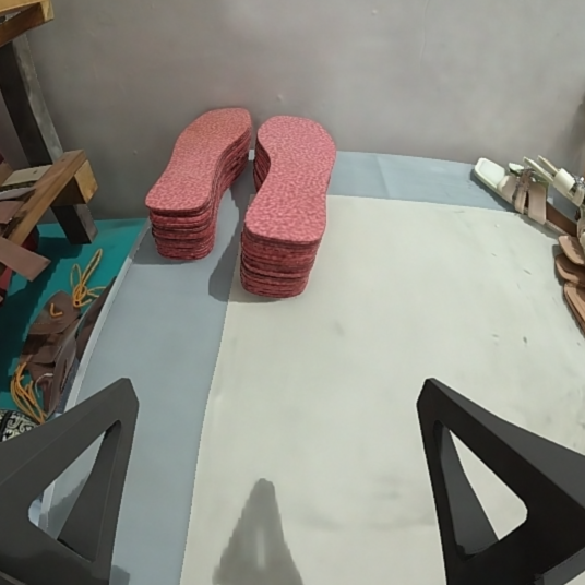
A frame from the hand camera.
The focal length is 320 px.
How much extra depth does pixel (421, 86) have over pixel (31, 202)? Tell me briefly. Around 78mm, I think.
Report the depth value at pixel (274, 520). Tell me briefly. About 162mm.
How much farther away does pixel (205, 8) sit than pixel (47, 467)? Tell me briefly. Looks like 232mm.
